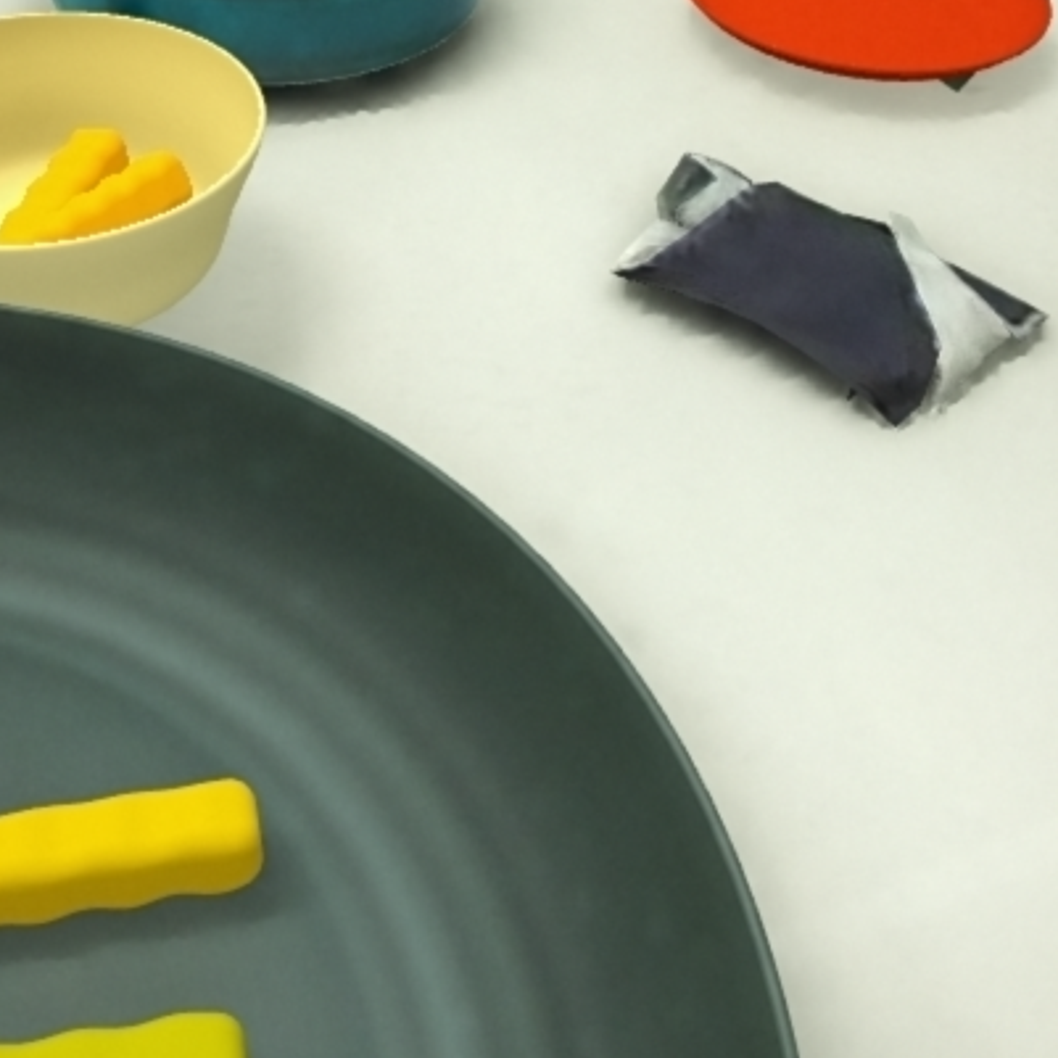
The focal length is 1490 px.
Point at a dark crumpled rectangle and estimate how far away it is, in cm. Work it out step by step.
Location: (879, 349)
Edge pixels: (660, 190), (980, 364)
Size in pixels = sqrt((980 - 660)^2 + (364 - 190)^2) = 364 px
Physical size: about 7.5 cm
Depth = focal length * physical size / size in pixels = 1490 * 7.5 / 364 = 30.7 cm
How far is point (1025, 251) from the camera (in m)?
0.323
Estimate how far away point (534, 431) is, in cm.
27.1
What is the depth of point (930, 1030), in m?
0.190
